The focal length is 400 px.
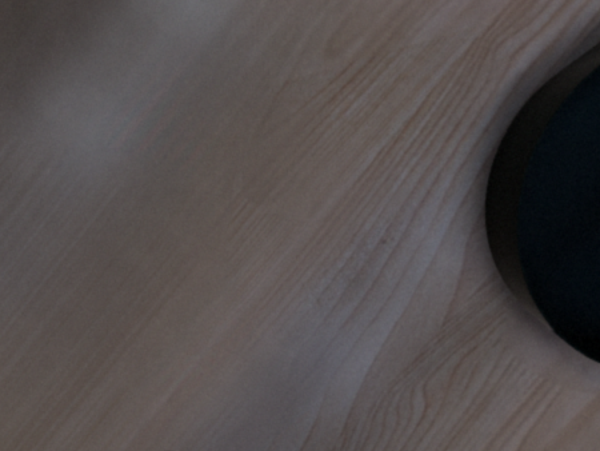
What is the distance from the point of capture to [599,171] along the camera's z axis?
0.191 m

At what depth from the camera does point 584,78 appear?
0.154m

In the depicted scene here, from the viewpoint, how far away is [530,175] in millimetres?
191

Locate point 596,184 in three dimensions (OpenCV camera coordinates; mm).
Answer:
(148, -21, 192)

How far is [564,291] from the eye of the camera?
205mm

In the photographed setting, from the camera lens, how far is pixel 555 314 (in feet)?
0.681

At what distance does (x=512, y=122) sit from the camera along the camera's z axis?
0.186 meters

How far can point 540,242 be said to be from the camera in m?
0.199

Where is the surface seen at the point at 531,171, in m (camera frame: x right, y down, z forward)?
(0.113, -0.027, 0.190)

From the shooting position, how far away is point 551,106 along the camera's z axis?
162 millimetres

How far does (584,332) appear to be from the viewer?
21.0 centimetres

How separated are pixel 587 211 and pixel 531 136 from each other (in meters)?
0.063

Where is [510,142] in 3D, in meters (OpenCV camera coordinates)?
(0.098, -0.039, 0.181)

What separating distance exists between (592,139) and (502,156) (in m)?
0.049
